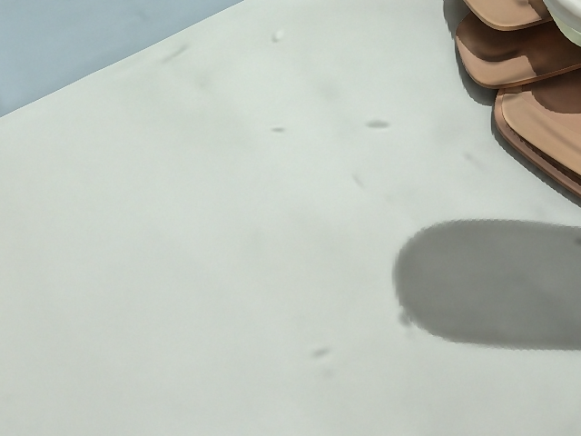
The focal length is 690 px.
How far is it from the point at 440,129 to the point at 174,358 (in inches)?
6.09

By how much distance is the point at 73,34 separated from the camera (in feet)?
1.218

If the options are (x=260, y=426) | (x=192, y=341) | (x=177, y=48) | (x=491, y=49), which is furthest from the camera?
(x=177, y=48)

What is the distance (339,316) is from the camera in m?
0.268

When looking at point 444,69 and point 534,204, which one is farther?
point 444,69

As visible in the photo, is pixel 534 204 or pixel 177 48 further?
pixel 177 48

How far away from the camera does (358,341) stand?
0.262 m

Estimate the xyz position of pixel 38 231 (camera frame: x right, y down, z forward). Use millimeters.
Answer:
(-111, 6, 301)

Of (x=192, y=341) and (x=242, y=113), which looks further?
(x=242, y=113)

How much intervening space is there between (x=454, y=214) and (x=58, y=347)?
0.556 feet

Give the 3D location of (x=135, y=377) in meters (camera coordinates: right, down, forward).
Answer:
(-0.059, 0.061, 0.261)

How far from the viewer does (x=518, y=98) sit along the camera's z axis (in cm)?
31.1

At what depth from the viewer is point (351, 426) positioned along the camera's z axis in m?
0.246

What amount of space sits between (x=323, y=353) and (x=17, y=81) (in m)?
0.219

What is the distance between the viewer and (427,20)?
35.1cm

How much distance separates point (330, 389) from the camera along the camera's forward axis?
25.3 centimetres

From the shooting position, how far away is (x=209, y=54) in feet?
1.154

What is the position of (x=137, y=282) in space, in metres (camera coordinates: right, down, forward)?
(-0.063, 0.027, 0.284)

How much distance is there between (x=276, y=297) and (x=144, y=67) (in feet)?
0.490

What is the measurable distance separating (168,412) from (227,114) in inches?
5.66

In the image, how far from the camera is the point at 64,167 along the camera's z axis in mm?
319

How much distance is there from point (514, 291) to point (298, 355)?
8.7 centimetres

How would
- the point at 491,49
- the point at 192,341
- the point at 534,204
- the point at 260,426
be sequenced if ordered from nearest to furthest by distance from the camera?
the point at 260,426
the point at 192,341
the point at 534,204
the point at 491,49
